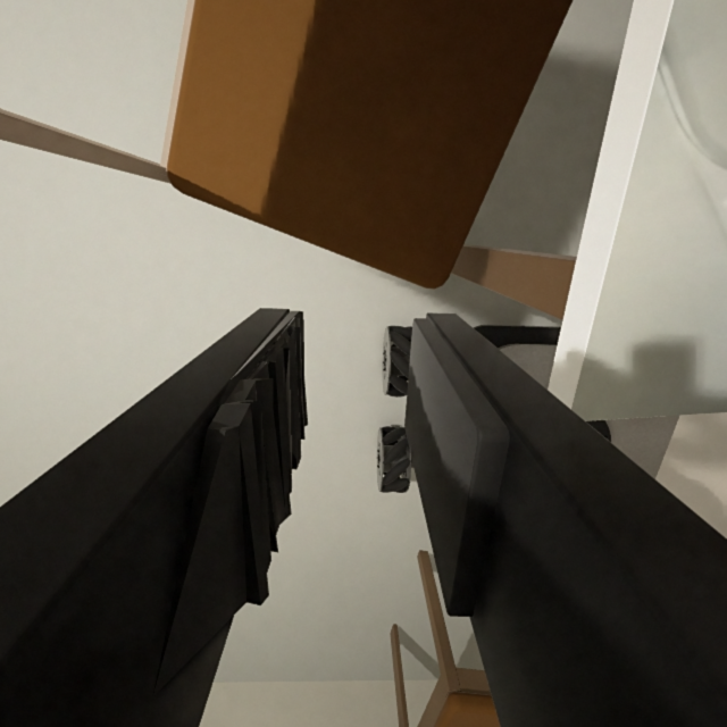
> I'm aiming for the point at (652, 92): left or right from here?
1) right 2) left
1
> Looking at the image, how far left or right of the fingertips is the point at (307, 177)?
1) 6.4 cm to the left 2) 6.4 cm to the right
1
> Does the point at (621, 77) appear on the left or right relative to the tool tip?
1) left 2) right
2
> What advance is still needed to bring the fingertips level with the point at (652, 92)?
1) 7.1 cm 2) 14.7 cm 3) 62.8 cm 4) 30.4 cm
2
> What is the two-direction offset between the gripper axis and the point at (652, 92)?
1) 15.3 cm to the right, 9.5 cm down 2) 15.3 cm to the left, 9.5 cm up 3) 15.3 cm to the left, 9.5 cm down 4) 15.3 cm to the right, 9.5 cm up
4
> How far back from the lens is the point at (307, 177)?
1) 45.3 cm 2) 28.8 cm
1
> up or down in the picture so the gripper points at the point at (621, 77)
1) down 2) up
2
